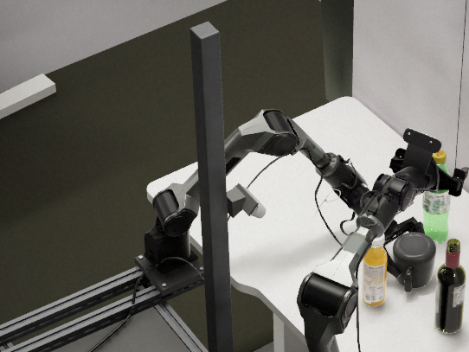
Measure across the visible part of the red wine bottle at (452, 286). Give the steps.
True span ≈ 6.1 cm
Endpoints: (436, 285), (465, 287)
Apparent span = √((465 − 436)² + (287 − 285)²) = 29 px
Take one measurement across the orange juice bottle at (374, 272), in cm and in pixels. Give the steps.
True span ≈ 5.3 cm
Endpoints: (361, 272), (386, 272)
Apparent span = 386 − 361 = 25 px
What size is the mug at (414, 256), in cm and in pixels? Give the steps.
True span ≈ 12.0 cm
Endpoints: (414, 232), (414, 288)
Apparent span = 288 − 232 = 56 px
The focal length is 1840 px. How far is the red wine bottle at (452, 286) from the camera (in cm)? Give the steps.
Distance = focal length × true span / apparent span = 1840 × 6.1 / 29 = 387.0 cm
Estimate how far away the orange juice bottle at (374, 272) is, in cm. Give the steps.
Distance = focal length × true span / apparent span = 1840 × 5.3 / 25 = 390.1 cm
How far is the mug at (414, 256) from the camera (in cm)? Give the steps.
Distance = focal length × true span / apparent span = 1840 × 12.0 / 56 = 394.3 cm
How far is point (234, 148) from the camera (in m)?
3.842
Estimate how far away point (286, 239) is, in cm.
411.9
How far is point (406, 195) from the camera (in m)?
3.409
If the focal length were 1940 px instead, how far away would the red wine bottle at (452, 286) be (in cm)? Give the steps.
Distance = focal length × true span / apparent span = 1940 × 6.1 / 29 = 408.1 cm
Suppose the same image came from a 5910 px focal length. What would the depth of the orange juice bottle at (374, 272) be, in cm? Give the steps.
Distance = focal length × true span / apparent span = 5910 × 5.3 / 25 = 1252.9 cm
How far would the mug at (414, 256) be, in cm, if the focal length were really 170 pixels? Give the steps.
Distance = focal length × true span / apparent span = 170 × 12.0 / 56 = 36.4 cm
